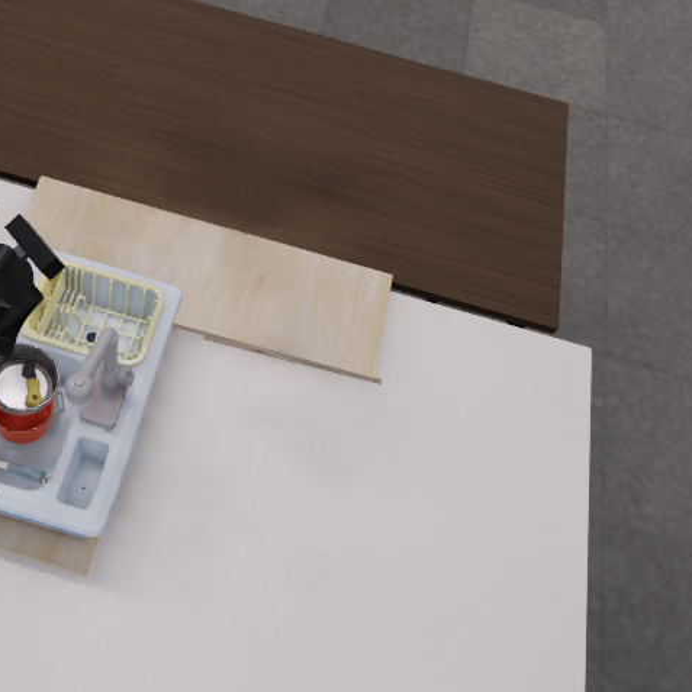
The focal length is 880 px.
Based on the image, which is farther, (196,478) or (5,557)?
(196,478)

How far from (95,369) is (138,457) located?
0.30 m

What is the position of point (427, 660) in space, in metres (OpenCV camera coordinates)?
(0.104, 0.421, 1.201)

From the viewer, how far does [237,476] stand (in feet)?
4.16

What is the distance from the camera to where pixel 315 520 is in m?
1.27

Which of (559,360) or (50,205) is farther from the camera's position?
(559,360)

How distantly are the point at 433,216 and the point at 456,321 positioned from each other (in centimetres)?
24.6

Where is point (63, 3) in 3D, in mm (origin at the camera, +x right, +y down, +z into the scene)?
(-582, -706, 1749)

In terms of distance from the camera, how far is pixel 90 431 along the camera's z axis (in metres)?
1.14

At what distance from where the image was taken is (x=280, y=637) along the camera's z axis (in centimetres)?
116.2

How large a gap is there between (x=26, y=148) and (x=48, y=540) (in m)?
0.75

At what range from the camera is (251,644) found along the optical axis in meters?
1.15

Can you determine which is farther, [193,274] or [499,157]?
[499,157]

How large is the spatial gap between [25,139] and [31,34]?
0.955 ft

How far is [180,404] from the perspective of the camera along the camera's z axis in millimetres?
1307

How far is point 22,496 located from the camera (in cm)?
106.2

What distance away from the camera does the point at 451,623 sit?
1.24 m
